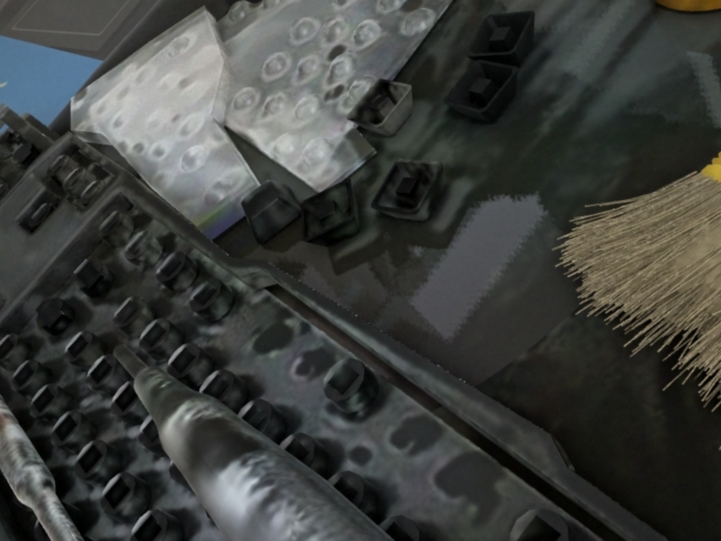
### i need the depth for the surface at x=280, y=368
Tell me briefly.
239 mm or so.

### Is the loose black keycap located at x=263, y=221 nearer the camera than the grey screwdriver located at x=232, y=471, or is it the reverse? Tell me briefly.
the grey screwdriver

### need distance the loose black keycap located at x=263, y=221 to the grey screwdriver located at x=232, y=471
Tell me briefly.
Estimated: 109 mm.

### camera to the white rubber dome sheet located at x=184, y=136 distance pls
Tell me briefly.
Roughly 330 mm.

